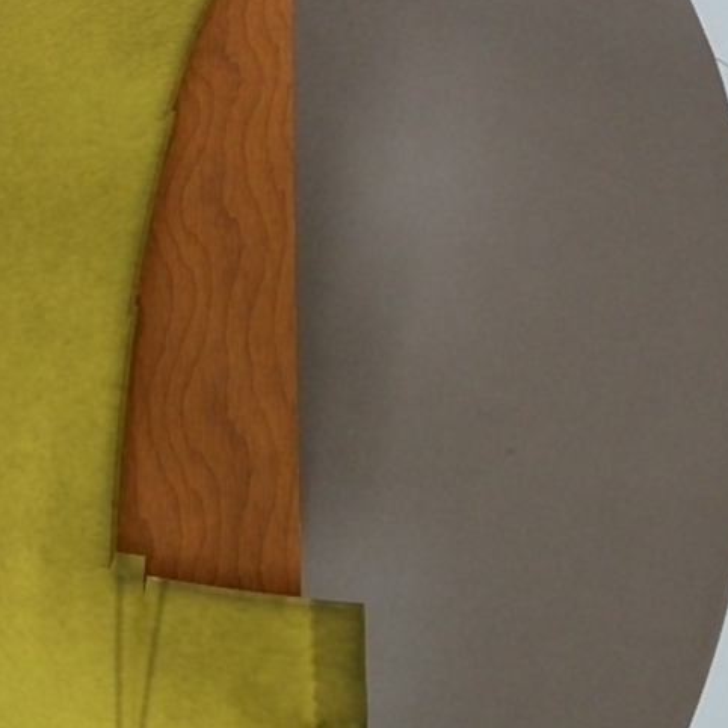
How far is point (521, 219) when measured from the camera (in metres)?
0.28

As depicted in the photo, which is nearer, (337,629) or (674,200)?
(337,629)

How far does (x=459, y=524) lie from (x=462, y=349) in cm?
8.9

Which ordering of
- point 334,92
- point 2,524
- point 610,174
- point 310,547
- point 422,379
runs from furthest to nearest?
point 610,174 > point 334,92 > point 422,379 > point 310,547 > point 2,524

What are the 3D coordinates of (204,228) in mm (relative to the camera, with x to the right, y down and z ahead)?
(-46, -41, 143)

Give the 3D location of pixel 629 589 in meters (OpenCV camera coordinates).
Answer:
(0.161, 0.127, 0.258)

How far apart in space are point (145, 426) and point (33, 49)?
0.503 feet

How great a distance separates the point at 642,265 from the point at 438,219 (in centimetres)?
13.8

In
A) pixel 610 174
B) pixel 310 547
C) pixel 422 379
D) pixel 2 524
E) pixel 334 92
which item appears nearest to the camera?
pixel 2 524

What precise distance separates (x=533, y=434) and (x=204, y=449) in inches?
7.37

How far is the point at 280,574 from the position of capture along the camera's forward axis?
130mm

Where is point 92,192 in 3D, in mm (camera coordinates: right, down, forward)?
(-80, -54, 136)

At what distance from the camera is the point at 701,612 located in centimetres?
25.8

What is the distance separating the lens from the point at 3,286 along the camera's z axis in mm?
127

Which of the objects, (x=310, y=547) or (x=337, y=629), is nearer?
(x=337, y=629)

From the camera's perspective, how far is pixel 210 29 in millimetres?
157

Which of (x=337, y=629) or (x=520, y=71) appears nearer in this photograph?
(x=337, y=629)

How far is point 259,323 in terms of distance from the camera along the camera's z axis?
0.14 meters

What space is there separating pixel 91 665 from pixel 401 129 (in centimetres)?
29.7

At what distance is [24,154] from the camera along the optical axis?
0.14 meters

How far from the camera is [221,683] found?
115mm

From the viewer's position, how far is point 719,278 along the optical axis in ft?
0.98

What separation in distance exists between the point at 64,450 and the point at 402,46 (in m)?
0.31
